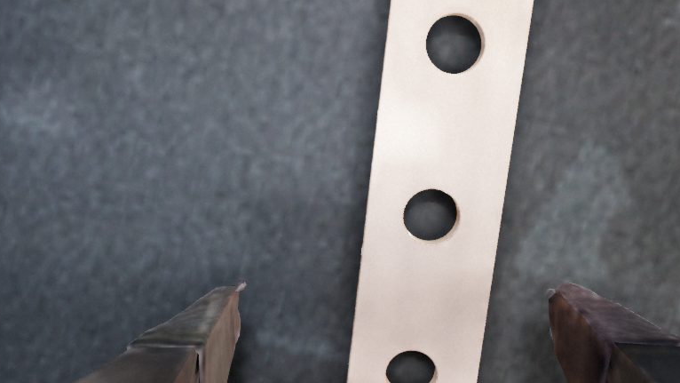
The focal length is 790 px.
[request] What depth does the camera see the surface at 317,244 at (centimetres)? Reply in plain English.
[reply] It's about 17.3 centimetres away.
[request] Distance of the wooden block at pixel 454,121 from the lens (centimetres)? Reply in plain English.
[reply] Roughly 16.3 centimetres from the viewpoint.
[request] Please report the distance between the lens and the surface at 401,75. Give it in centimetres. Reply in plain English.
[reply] It's 16.2 centimetres away.
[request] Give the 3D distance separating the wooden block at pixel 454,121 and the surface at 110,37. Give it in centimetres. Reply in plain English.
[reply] About 7.4 centimetres, straight-line.
